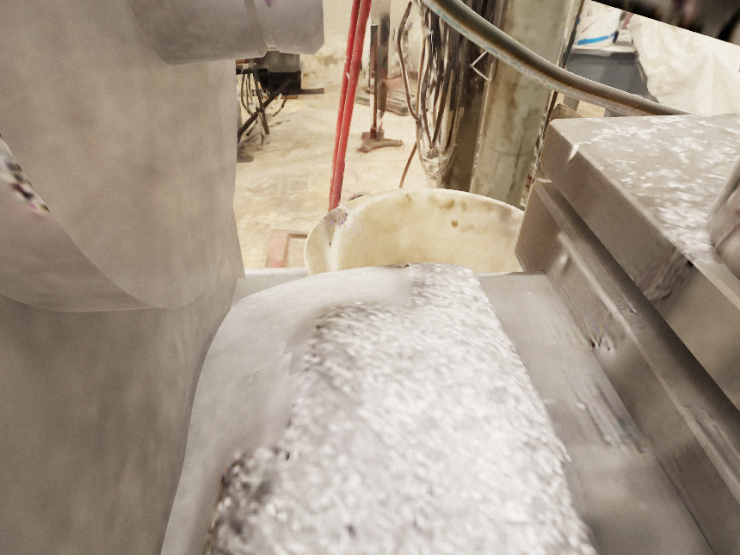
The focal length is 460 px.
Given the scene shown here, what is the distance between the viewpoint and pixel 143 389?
0.422 ft

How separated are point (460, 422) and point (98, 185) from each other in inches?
5.09

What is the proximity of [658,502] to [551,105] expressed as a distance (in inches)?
58.30

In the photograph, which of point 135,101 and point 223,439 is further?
point 223,439

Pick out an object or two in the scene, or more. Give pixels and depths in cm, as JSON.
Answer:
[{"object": "long red pole", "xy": [346, 103], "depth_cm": 151.8}]

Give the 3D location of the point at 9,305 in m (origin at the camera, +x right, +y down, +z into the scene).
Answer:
(-0.063, 0.005, 0.077)

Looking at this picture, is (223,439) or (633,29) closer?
(223,439)

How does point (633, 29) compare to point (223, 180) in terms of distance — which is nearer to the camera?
point (223, 180)

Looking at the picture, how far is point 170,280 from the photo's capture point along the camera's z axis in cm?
10.1

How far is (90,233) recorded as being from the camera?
0.222 ft

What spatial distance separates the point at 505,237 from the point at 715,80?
1291 millimetres

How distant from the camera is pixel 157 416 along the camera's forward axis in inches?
5.44

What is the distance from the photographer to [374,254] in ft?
1.665

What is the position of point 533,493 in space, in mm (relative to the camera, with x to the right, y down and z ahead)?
(52, 70, 149)

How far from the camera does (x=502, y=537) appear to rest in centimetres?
13.6

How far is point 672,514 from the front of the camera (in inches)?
6.38

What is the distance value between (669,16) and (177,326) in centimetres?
15.3

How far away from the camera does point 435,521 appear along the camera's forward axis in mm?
135
